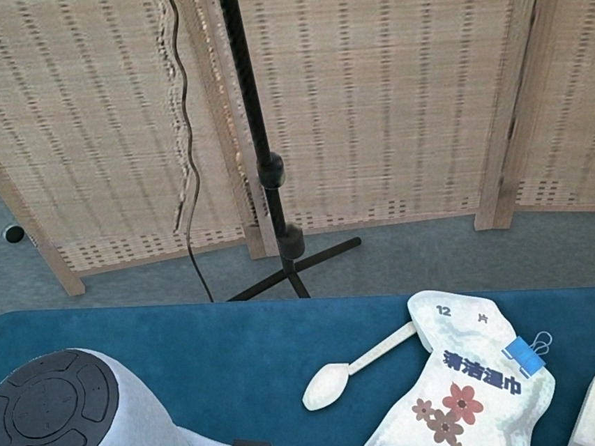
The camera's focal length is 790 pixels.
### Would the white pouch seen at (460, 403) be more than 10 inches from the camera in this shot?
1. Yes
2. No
1.

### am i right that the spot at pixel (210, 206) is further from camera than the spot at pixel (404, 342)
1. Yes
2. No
1.

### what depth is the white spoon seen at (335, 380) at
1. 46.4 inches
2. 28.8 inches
2.

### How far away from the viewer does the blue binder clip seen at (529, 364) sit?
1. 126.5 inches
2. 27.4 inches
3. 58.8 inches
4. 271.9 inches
2.

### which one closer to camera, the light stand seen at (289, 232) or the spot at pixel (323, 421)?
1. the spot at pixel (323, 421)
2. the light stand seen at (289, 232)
1.

